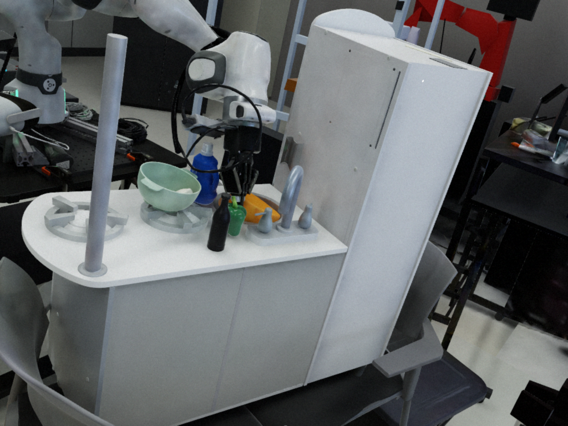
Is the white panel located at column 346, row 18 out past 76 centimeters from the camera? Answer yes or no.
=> yes
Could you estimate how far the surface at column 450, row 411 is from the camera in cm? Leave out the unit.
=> 165.6
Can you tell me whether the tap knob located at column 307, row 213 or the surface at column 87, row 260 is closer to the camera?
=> surface at column 87, row 260
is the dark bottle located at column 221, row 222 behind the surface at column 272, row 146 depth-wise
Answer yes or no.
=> no
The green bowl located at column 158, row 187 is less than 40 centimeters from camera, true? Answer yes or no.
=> no
